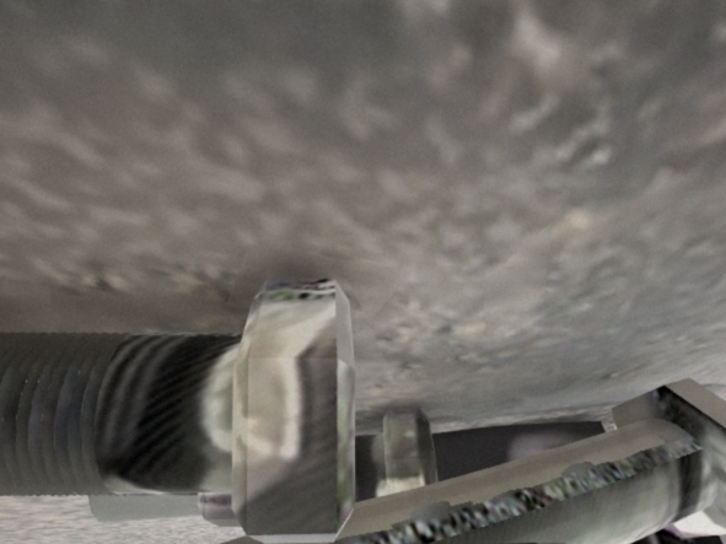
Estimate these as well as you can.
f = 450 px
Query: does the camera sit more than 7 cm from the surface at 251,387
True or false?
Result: True.
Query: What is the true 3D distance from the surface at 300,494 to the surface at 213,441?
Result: 2.7 cm.
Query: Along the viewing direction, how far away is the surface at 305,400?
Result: 10.6 cm.
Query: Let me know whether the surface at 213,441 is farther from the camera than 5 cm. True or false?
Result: True.
